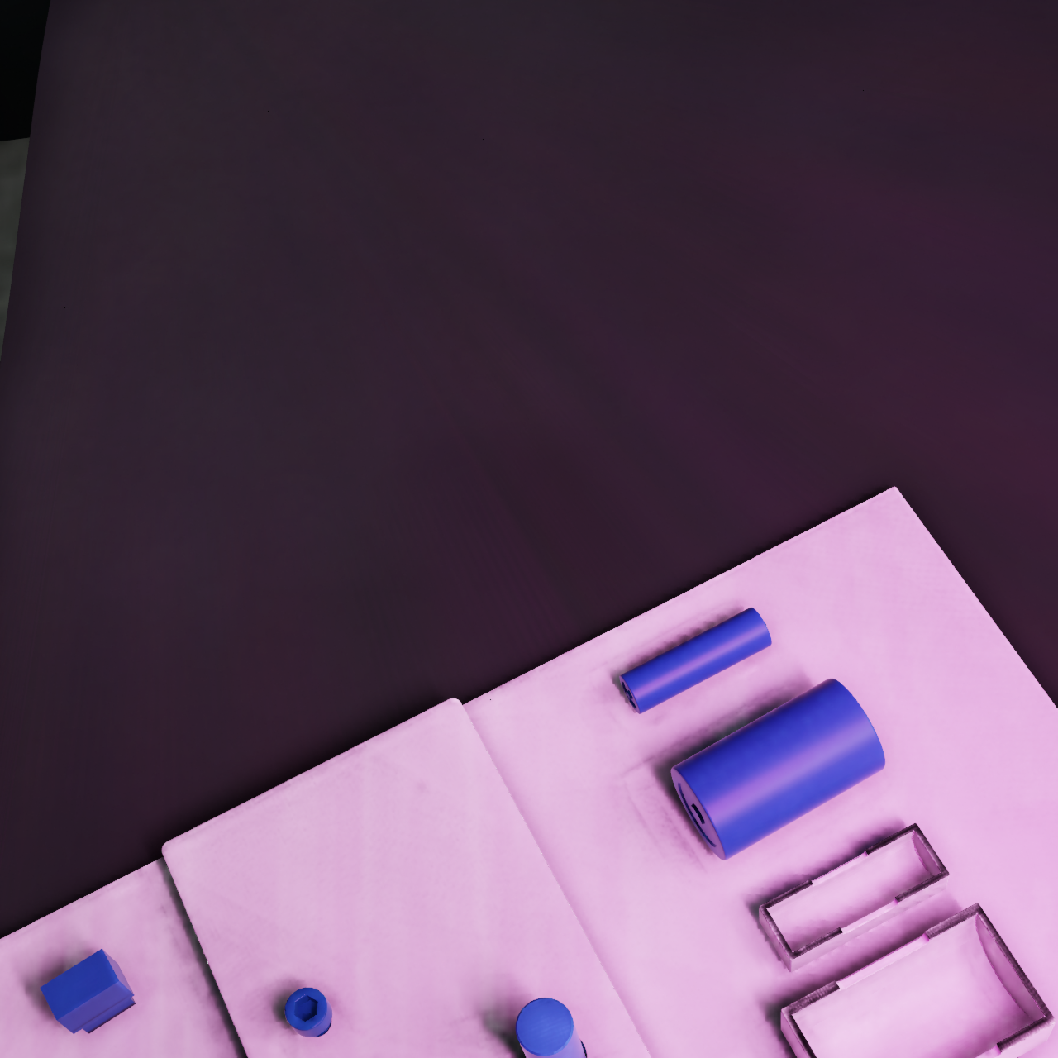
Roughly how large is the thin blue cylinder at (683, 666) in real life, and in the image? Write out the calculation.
True size ≈ 5.1 cm
Opposite edges: (626, 696), (765, 624)
Size in the image = √((765 - 626)² + (696 - 624)²) = 157 px
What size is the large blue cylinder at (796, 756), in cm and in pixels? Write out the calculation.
True size ≈ 6.2 cm
Opposite edges: (690, 819), (867, 716)
Size in the image = √((867 - 690)² + (819 - 716)²) = 205 px
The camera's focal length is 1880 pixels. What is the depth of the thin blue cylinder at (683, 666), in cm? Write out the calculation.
Depth = focal length · true size / size in the image = 1880 · 5.1 / 157 = 61.1 cm
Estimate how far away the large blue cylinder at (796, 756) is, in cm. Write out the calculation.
Depth = focal length · true size / size in the image = 1880 · 6.2 / 205 = 56.9 cm
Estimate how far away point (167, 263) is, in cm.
73.7
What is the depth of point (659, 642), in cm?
62.5
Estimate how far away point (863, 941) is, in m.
0.568
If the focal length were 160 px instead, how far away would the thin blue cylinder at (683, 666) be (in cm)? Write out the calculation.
Depth = focal length · true size / size in the image = 160 · 5.1 / 157 = 5.2 cm
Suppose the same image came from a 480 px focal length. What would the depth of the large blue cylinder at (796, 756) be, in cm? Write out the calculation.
Depth = focal length · true size / size in the image = 480 · 6.2 / 205 = 14.5 cm
